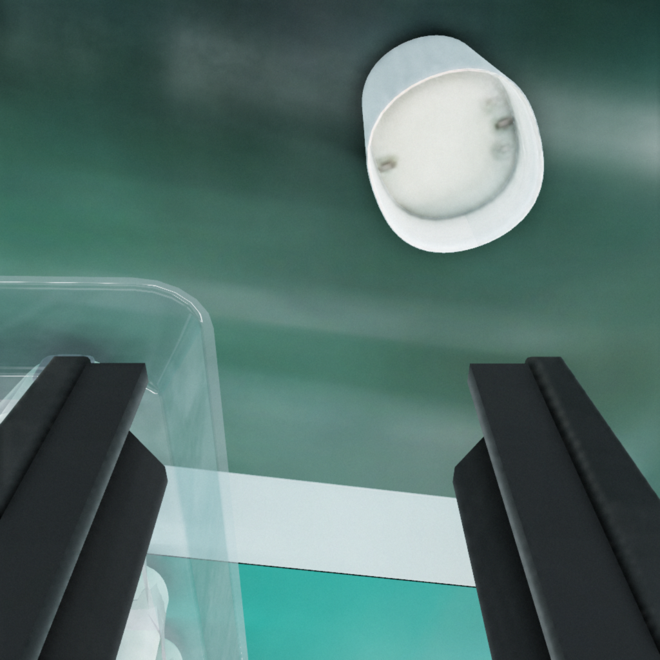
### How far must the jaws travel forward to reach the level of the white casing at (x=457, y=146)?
That'd be 1.7 inches.

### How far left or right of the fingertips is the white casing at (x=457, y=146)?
1.0 inches to the right, approximately.

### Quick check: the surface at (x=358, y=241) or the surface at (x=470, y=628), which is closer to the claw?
That would be the surface at (x=358, y=241).

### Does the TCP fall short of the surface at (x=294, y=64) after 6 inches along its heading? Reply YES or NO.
NO

